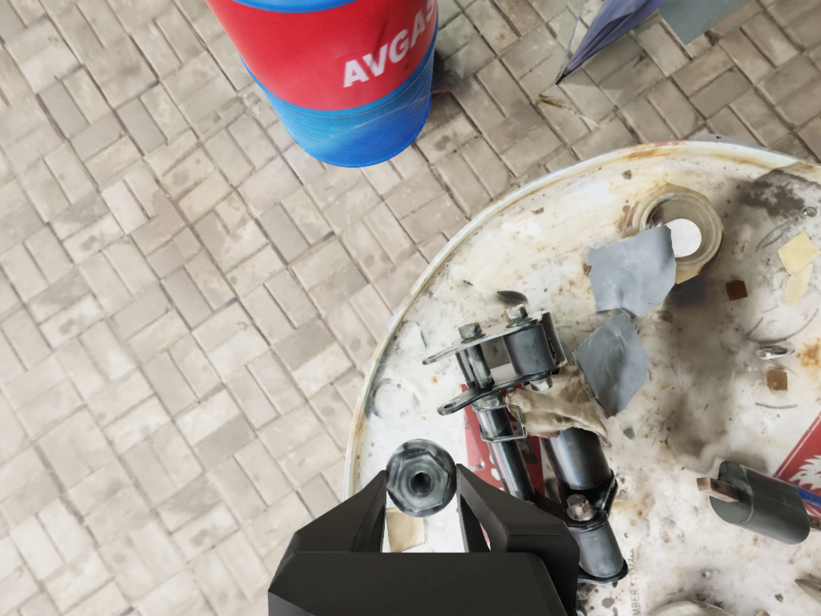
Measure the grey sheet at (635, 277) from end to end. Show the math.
True size: about 6.8 cm
Opposite edges: (624, 238), (646, 313)
Apparent size = sqrt((646 - 624)^2 + (313 - 238)^2) = 78 px
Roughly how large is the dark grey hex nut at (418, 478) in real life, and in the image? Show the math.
True size: about 3.5 cm
Opposite edges: (386, 478), (456, 478)
Apparent size = 456 - 386 = 70 px
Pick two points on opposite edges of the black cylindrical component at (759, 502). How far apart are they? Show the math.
True size: about 4.6 cm
Opposite edges: (749, 530), (769, 476)
Apparent size = sqrt((769 - 749)^2 + (530 - 476)^2) = 58 px
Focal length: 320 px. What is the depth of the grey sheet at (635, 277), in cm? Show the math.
Depth = focal length * true size / apparent size = 320 * 6.8 / 78 = 27.9 cm
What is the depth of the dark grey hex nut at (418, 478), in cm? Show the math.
Depth = focal length * true size / apparent size = 320 * 3.5 / 70 = 16.0 cm
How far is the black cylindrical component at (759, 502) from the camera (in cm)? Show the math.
Depth = focal length * true size / apparent size = 320 * 4.6 / 58 = 25.4 cm
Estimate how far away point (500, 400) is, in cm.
22.3
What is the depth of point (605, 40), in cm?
104.7
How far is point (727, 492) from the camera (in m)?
0.252
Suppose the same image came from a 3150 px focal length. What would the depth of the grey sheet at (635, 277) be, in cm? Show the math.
Depth = focal length * true size / apparent size = 3150 * 6.8 / 78 = 274.6 cm
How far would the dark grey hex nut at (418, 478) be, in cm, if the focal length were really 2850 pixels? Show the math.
Depth = focal length * true size / apparent size = 2850 * 3.5 / 70 = 142.5 cm
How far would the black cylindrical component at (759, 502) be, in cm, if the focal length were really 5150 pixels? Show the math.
Depth = focal length * true size / apparent size = 5150 * 4.6 / 58 = 408.4 cm
